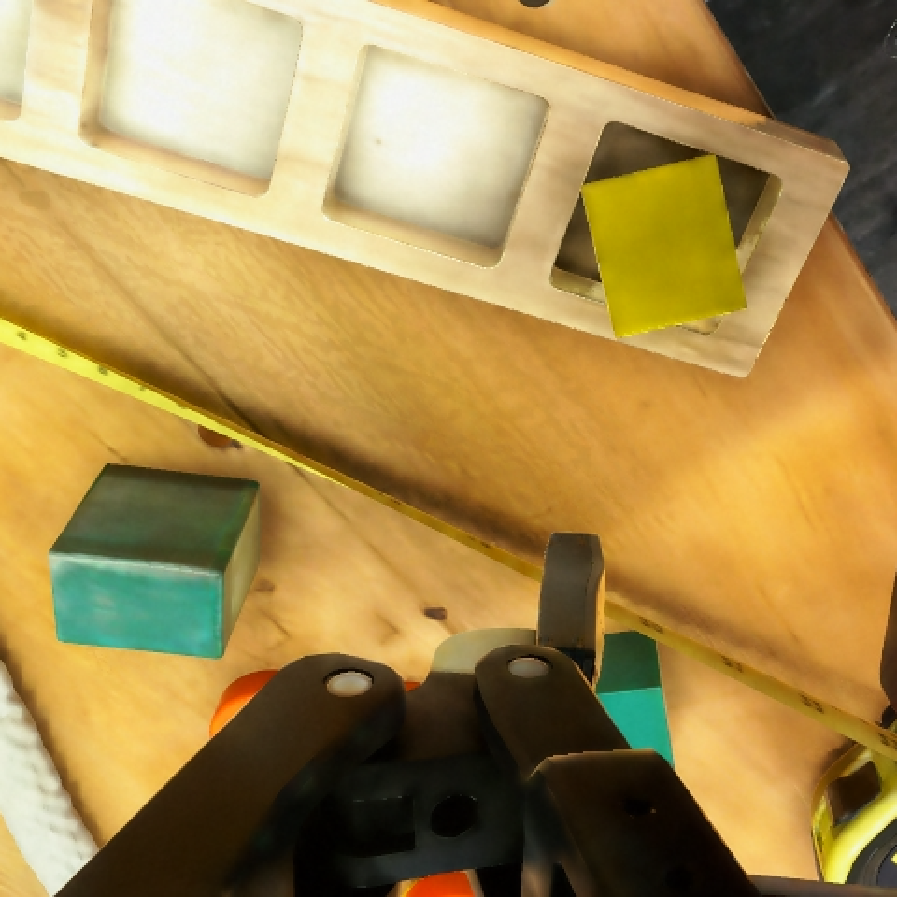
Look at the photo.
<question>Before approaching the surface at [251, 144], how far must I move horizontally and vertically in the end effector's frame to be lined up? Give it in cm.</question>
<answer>9.4cm to the left and 5.5cm up</answer>
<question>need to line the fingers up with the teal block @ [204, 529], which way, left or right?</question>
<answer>Left</answer>
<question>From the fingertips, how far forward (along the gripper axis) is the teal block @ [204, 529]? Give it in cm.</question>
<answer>9.4cm</answer>
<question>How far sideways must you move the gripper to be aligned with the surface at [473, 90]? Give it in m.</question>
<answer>0.046m to the left</answer>
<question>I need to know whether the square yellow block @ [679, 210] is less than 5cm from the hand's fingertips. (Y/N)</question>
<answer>N</answer>
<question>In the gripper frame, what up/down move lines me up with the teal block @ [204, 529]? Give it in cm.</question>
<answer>3.4cm down</answer>
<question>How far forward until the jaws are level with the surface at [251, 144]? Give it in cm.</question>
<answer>9.8cm</answer>
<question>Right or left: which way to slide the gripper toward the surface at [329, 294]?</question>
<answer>Left</answer>
